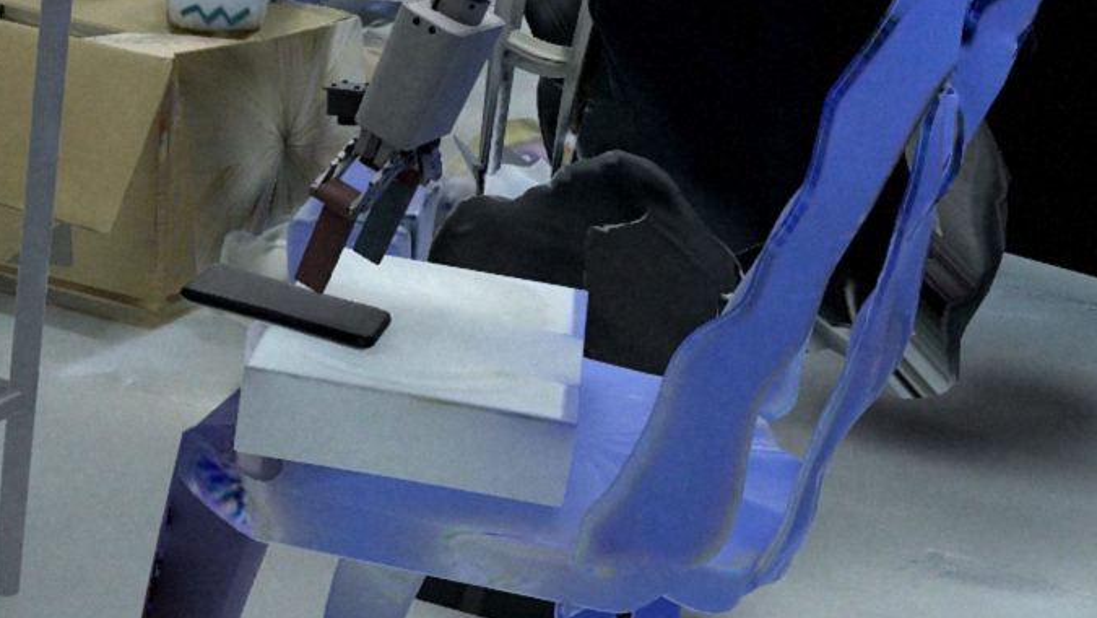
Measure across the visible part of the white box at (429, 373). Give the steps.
Real size ≈ 20.6 cm
Edges: (258, 344), (579, 399)
Apparent size = √((579 − 258)² + (399 − 344)²) = 326 px
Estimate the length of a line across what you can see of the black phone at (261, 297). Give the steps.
Real size ≈ 13.6 cm
Edges: (193, 279), (383, 332)
Apparent size = √((383 − 193)² + (332 − 279)²) = 197 px
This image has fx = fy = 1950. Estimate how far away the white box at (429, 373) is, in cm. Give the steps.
Depth = focal length × real size / apparent size = 1950 × 20.6 / 326 = 123.2 cm
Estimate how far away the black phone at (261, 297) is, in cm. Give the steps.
Depth = focal length × real size / apparent size = 1950 × 13.6 / 197 = 134.6 cm
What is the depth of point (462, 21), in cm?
118.5
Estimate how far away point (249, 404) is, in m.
1.202
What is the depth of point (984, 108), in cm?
120.0
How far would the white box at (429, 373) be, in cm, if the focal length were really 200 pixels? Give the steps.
Depth = focal length × real size / apparent size = 200 × 20.6 / 326 = 12.6 cm
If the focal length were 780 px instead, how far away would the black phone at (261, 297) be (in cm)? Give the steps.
Depth = focal length × real size / apparent size = 780 × 13.6 / 197 = 53.8 cm
